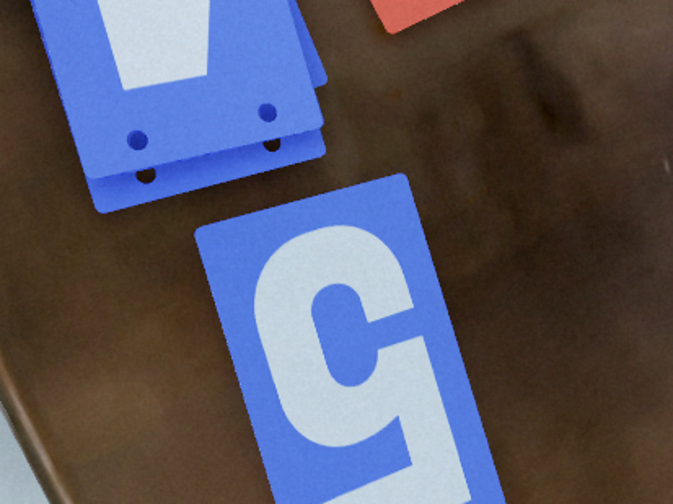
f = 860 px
- the depth at the spot at pixel 329,286?
1. 288 millimetres
2. 600 millimetres
- 1
- the depth at the spot at pixel 136,5?
1. 172 millimetres
2. 267 millimetres
- 2
- the depth at the spot at pixel 400,219?
1. 211 millimetres
2. 104 millimetres
3. 300 millimetres
4. 148 millimetres
- 3
- the depth at the blue card located at 375,478?
1. 471 millimetres
2. 105 millimetres
3. 173 millimetres
4. 285 millimetres
- 4
- the depth at the spot at pixel 290,101?
1. 595 millimetres
2. 282 millimetres
- 2
- the depth at the spot at pixel 106,64?
1. 451 millimetres
2. 262 millimetres
- 2
